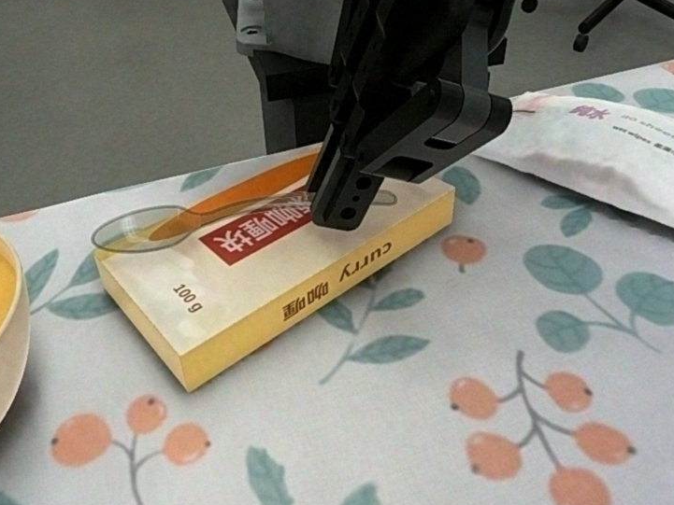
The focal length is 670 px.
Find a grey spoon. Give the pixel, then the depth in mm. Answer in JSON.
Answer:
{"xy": [174, 223], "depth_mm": 291}

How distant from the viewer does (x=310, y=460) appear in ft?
0.765

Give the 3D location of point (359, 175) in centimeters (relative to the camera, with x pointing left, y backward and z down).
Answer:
(-0.9, -25.9, -3.0)

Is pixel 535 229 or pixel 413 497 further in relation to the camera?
pixel 535 229

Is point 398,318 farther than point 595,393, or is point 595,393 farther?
point 398,318

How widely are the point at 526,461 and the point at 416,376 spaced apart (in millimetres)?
50

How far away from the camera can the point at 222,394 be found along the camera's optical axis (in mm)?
255

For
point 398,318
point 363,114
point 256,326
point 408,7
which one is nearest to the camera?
point 408,7

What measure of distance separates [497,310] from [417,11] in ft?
0.432

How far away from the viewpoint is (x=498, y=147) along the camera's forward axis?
369 millimetres

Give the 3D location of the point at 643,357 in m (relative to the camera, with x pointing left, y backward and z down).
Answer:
(-0.118, -0.266, 0.041)

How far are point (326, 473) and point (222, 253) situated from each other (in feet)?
0.337

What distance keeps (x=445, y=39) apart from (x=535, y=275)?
0.137 meters

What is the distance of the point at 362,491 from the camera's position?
22.4cm

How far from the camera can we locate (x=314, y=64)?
438mm

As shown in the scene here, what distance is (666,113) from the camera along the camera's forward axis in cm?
41.0

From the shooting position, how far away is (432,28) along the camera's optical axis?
203mm

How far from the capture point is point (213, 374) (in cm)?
25.9
